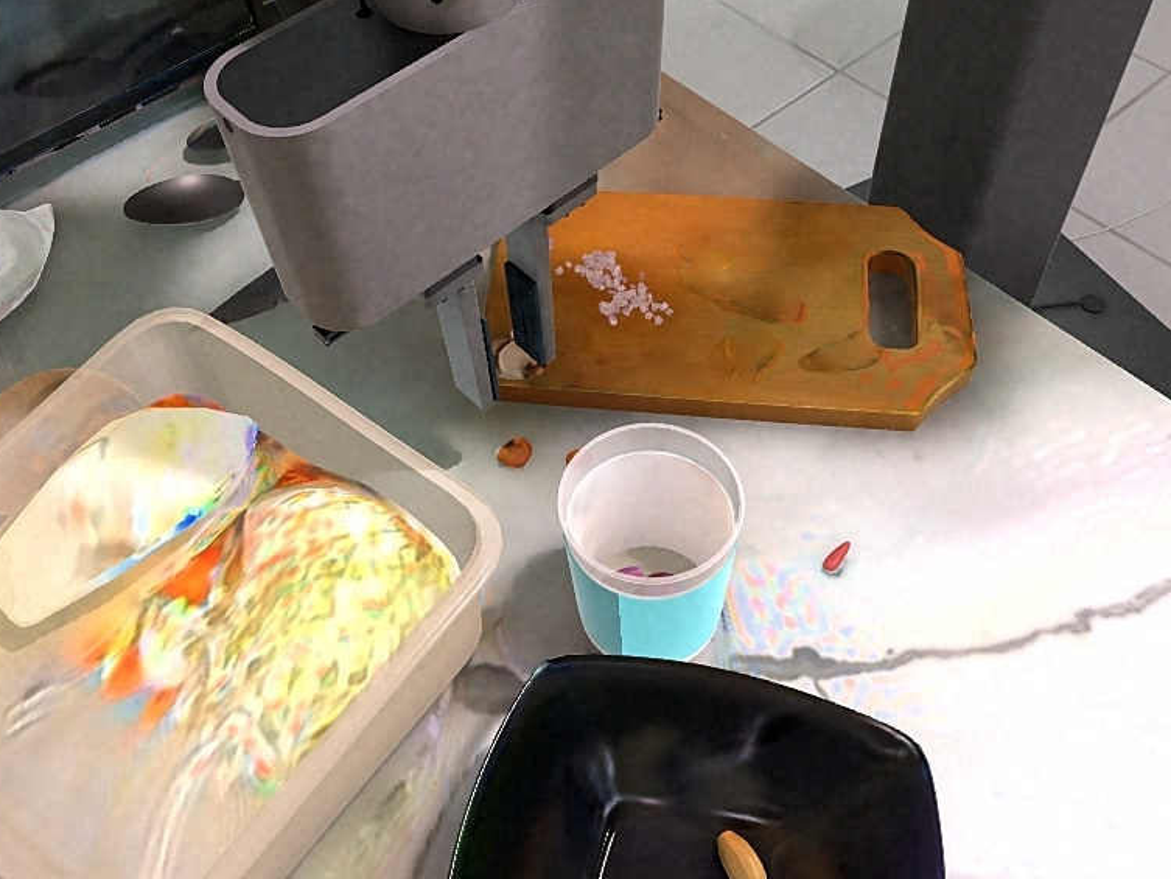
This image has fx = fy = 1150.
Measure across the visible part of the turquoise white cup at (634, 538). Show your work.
Actual span ≈ 6.0 cm
Opposite edges: (563, 533), (735, 547)
Span in the image = √((735 - 563)² + (547 - 533)²) = 173 px
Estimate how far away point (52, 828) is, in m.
0.404
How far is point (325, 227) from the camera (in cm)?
34.4
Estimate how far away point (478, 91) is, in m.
0.352
